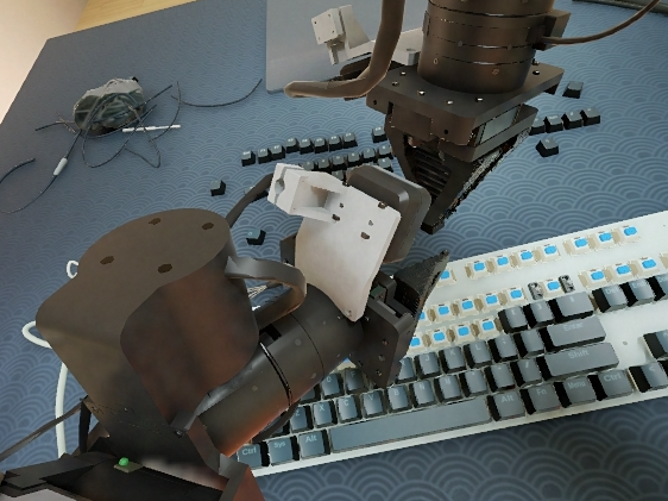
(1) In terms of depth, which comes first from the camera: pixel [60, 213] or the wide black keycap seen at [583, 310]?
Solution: wide black keycap seen at [583, 310]
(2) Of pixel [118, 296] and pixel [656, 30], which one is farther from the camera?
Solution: pixel [656, 30]
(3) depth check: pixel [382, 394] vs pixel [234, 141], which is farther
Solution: pixel [234, 141]
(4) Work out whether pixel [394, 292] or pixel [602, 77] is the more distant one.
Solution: pixel [602, 77]
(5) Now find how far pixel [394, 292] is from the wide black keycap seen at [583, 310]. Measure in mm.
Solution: 157
